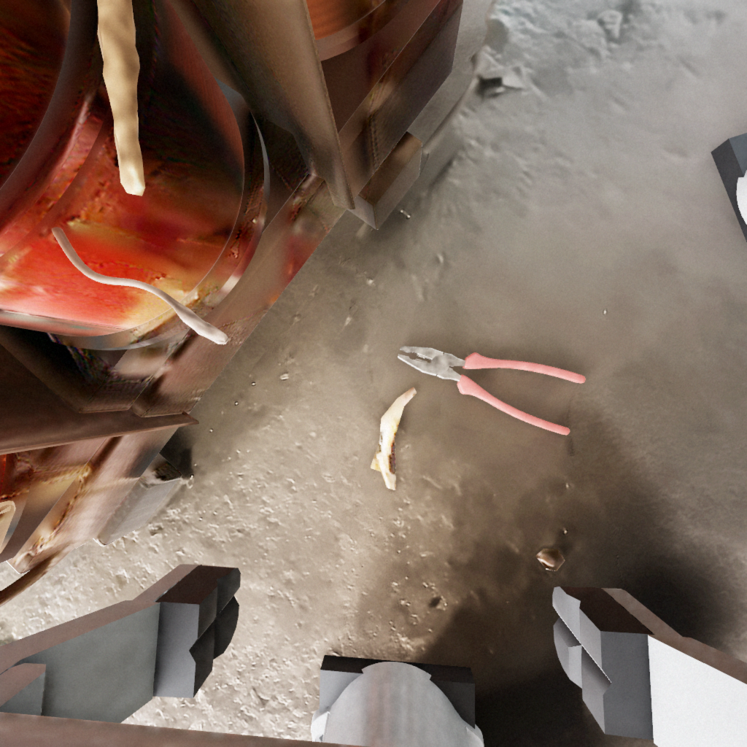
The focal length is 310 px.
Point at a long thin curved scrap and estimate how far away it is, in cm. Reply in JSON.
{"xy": [384, 459], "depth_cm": 36.4}
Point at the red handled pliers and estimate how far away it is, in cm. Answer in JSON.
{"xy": [439, 370], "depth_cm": 36.1}
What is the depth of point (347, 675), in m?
0.342
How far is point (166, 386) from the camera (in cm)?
27.5
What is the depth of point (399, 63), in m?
0.273
